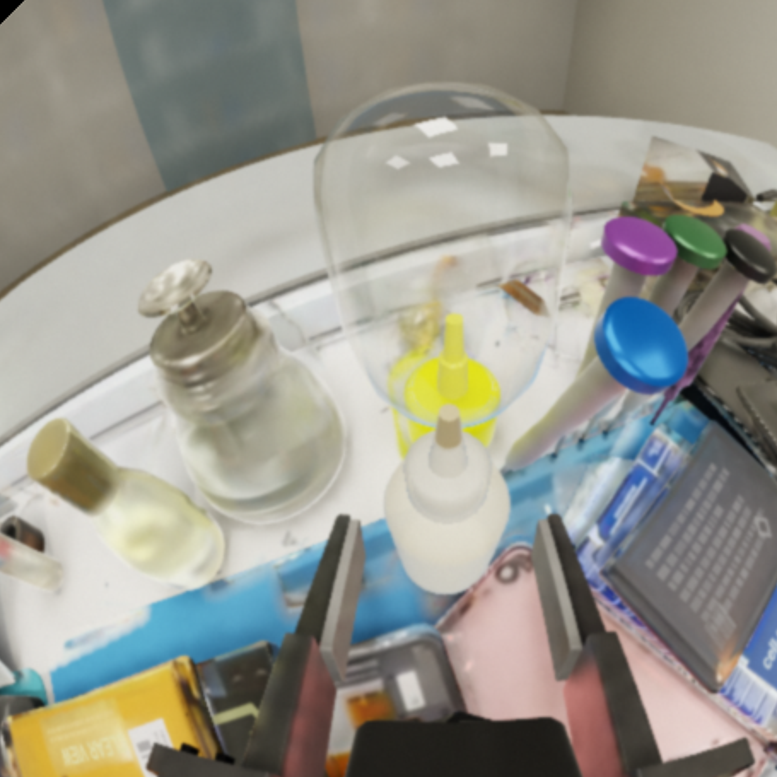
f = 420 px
Prompt: Would a 5 cm advance of the TCP along its approach vector fall short of the glass pump bottle at 299,443? True or false?
Response: false

Prompt: Fingertip proximity: the point at 70,535 or the point at 762,439?
Response: point at 762,439

Prompt: to reach the glass pump bottle at 299,443 do the jaws go right? True or false?
Response: false

